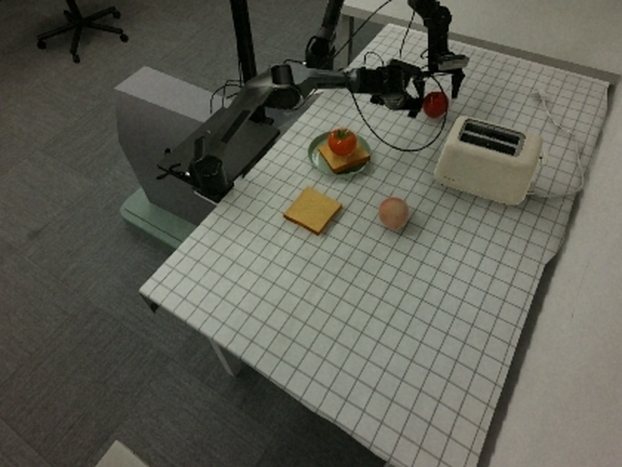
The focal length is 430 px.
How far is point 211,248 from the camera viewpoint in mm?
1095

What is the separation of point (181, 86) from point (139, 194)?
2.235 ft

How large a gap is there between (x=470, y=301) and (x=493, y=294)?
0.197ft

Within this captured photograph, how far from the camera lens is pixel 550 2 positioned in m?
1.719

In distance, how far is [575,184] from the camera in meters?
1.189

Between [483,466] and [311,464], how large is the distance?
779mm

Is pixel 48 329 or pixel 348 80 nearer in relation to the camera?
pixel 348 80

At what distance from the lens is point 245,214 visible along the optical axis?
45.51 inches

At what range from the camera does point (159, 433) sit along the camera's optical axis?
1545 millimetres

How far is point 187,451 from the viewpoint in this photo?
1.511m

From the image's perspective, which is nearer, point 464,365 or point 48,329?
point 464,365

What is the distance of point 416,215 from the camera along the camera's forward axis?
3.735 ft

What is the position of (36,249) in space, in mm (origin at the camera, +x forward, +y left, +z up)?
(2013, 1304, -76)

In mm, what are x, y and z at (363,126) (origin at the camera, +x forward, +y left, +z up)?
(1345, -164, 334)

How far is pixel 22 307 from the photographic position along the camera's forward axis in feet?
6.038

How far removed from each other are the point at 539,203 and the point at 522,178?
15.8cm

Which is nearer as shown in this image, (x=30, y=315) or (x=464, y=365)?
(x=464, y=365)
